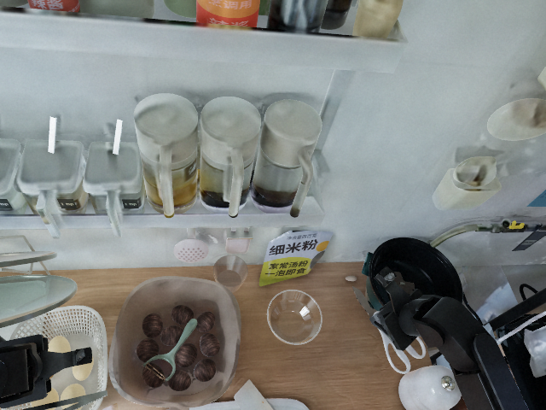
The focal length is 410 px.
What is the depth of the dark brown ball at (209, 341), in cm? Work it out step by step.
True span ≈ 4.7 cm
Edges: (209, 333), (209, 356)
Apparent span = 356 - 333 = 23 px
Distance = focal length · true span / apparent span = 410 · 4.7 / 23 = 83.8 cm
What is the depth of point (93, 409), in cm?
70.3
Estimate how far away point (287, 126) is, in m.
0.518
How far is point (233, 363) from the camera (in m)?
0.786
